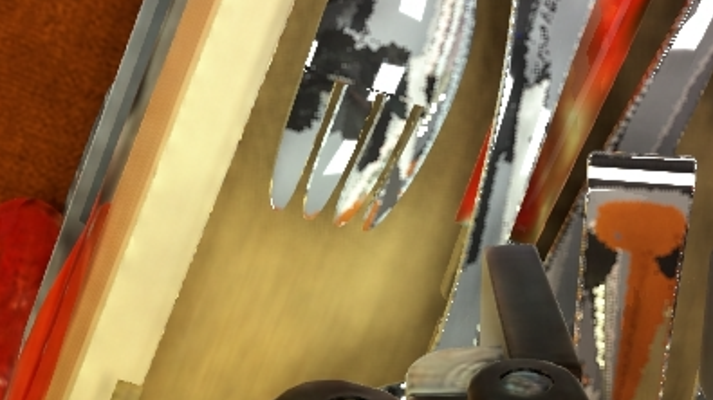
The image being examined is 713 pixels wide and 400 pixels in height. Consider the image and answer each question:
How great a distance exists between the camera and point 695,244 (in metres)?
0.210

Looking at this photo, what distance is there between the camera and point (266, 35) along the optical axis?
15.1 centimetres

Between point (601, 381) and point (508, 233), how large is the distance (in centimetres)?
2.6

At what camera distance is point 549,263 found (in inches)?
7.70

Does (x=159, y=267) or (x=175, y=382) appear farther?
(x=175, y=382)

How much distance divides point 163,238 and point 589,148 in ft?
0.254

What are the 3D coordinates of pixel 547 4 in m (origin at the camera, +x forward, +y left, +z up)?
(0.178, -0.028, 0.028)

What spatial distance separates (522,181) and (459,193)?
0.016m

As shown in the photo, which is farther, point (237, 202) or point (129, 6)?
point (129, 6)

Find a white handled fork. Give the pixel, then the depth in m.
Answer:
[378,47], 0.175 m

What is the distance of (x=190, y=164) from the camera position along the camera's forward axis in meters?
0.155

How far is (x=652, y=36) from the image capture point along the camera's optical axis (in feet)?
0.644

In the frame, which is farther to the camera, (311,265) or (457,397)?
(311,265)

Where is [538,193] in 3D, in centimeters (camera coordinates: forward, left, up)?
(19.1, -2.8, 0.1)

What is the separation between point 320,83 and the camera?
175 mm

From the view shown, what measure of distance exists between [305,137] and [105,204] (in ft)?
0.140

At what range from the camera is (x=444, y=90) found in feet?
0.599

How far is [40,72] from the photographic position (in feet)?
0.977
